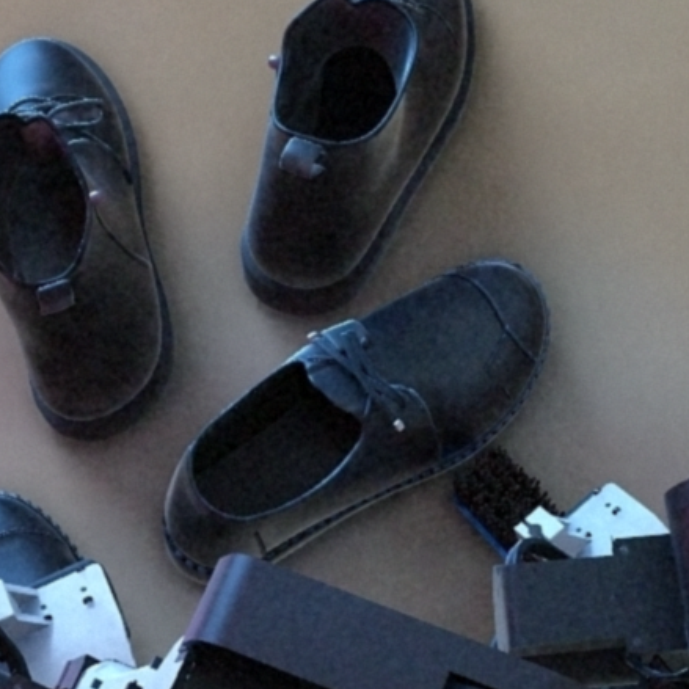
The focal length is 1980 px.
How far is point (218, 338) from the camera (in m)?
1.139
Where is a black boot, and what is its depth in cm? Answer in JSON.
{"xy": [61, 289], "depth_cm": 97.4}
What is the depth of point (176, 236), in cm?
116.7
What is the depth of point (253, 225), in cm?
109.6
